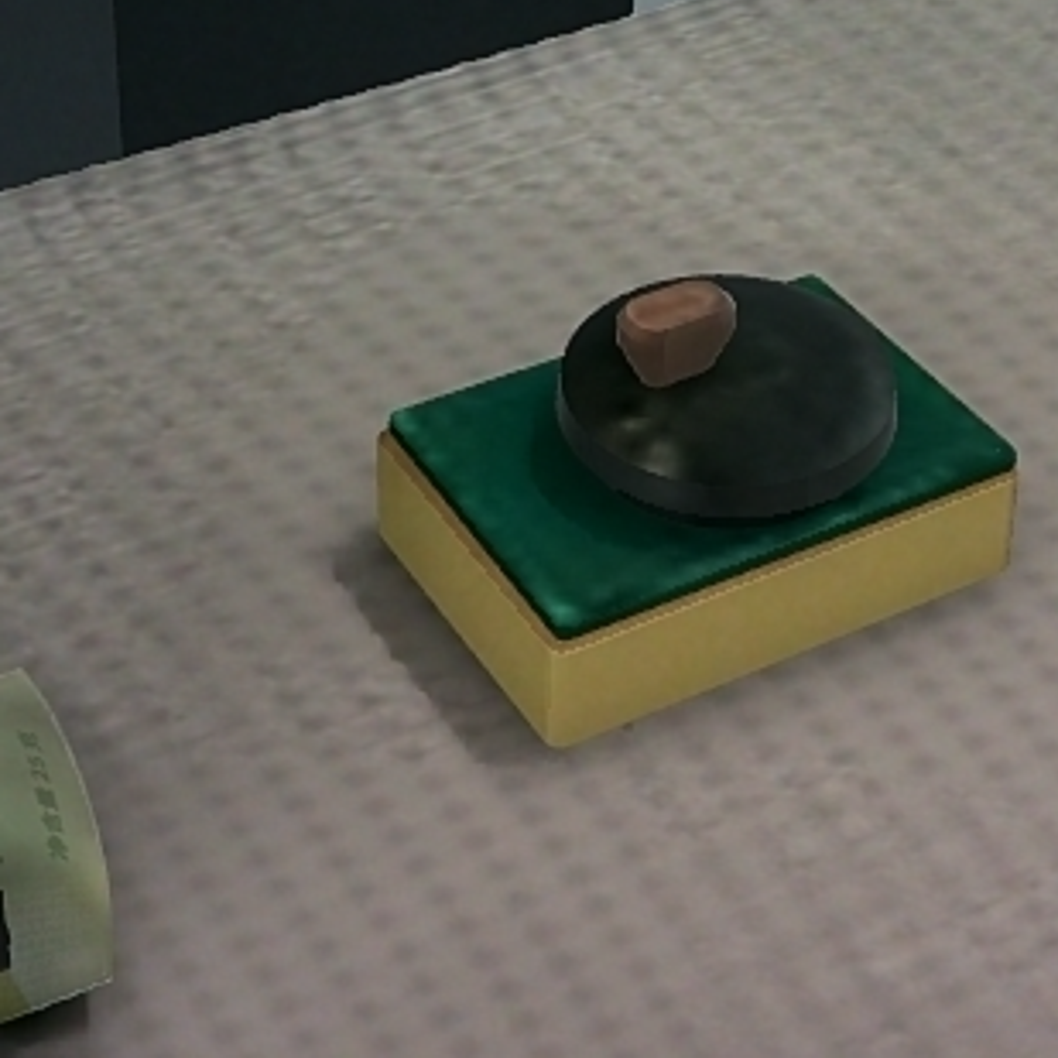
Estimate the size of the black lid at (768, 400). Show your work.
Real size: about 6.0 cm
Endpoints: (558, 400), (896, 400)
Apparent size = 896 - 558 = 338 px
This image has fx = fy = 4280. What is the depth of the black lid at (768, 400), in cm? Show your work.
Distance from the camera = focal length * real size / apparent size = 4280 * 6.0 / 338 = 76.0 cm
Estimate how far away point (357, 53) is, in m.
1.046
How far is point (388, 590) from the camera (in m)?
0.786
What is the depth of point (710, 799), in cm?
74.9
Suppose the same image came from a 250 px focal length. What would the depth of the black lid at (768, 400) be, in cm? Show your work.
Distance from the camera = focal length * real size / apparent size = 250 * 6.0 / 338 = 4.4 cm
